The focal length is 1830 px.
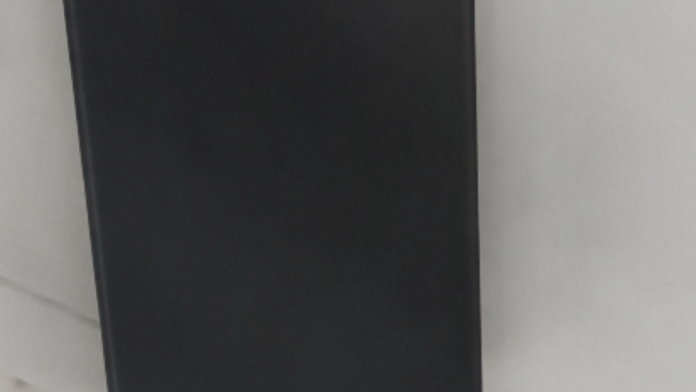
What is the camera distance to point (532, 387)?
20.1cm

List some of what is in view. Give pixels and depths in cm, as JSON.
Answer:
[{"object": "black rectangular block", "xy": [225, 264], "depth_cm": 16.4}]

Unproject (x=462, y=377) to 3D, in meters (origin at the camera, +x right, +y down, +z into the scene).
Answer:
(0.010, 0.017, 0.169)

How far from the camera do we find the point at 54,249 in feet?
0.631

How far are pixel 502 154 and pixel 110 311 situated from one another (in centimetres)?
4.6

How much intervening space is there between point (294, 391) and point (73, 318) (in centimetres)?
3.6

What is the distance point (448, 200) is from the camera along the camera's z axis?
16.2 cm

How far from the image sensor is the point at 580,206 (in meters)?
0.191

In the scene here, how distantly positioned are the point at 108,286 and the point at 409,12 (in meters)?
0.037

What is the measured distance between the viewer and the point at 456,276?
6.49 inches

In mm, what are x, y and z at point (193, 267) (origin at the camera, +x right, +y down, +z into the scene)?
(-14, 6, 164)

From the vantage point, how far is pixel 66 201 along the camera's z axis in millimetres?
190

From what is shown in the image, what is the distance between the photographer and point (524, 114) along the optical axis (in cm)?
18.7

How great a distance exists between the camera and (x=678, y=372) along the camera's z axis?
20.0cm
